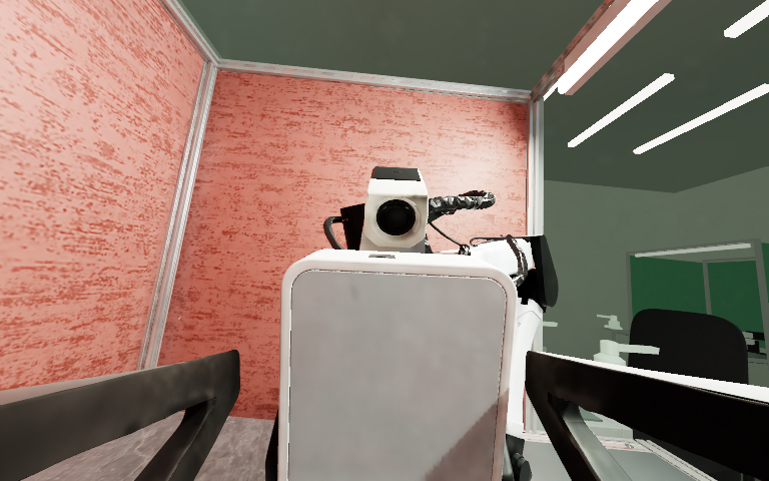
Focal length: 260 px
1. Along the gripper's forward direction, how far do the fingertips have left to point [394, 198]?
Looks like 1.9 inches.
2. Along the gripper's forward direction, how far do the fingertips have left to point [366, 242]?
Looks like 2.9 inches.
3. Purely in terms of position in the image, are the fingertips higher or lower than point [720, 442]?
In the image, the fingertips appear higher than point [720, 442].
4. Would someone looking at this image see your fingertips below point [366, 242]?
Yes.
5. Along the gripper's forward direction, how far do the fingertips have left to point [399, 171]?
Looks like 2.9 inches.
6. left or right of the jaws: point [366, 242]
From what I can see, left.
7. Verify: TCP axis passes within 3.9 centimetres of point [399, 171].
No
